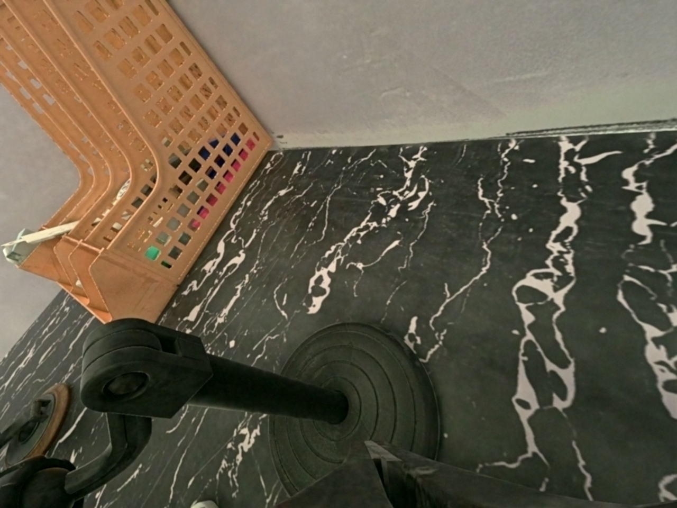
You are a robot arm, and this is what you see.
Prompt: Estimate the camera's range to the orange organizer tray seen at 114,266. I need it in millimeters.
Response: 294 millimeters

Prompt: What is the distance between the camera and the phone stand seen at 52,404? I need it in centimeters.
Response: 33 centimeters

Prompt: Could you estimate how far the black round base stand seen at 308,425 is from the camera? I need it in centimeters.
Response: 17 centimeters

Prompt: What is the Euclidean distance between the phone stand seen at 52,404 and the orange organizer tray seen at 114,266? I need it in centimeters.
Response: 19 centimeters

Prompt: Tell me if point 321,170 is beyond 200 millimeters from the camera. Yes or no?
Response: Yes

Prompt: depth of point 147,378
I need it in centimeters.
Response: 7 centimeters

